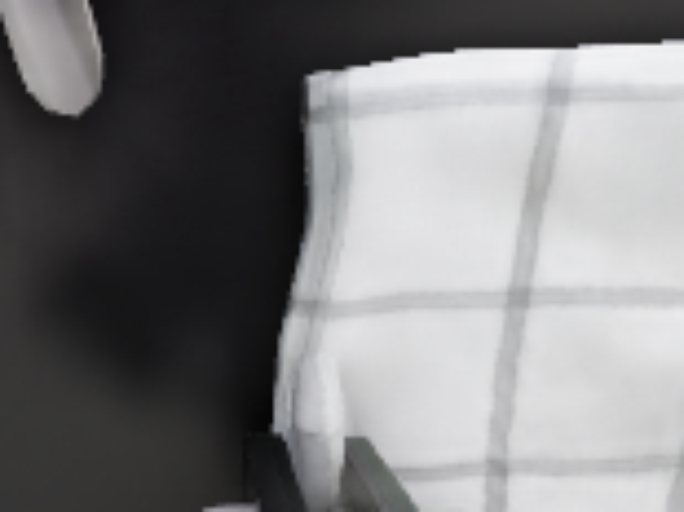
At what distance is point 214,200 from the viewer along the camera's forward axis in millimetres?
156

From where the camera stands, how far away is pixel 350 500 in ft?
0.494

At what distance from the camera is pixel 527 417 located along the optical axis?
0.577 ft

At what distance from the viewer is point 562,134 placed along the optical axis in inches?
6.35

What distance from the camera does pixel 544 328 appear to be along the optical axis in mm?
171

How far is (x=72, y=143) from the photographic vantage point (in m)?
0.148

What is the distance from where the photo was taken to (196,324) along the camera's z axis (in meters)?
0.162

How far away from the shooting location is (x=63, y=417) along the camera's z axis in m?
0.161
